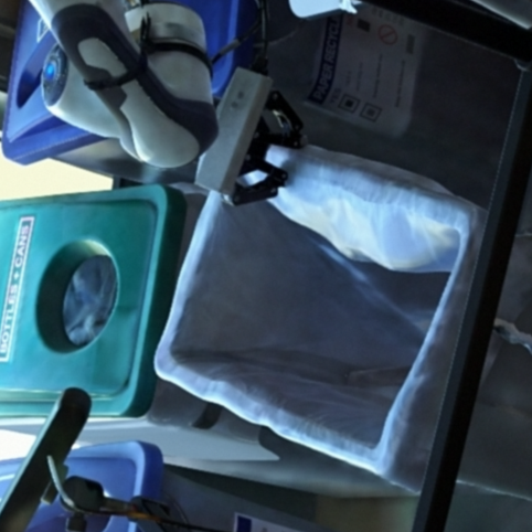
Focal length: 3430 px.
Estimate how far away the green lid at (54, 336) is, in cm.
429.9
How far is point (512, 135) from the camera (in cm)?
285.7
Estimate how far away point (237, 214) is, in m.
3.819
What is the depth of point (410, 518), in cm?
464.1
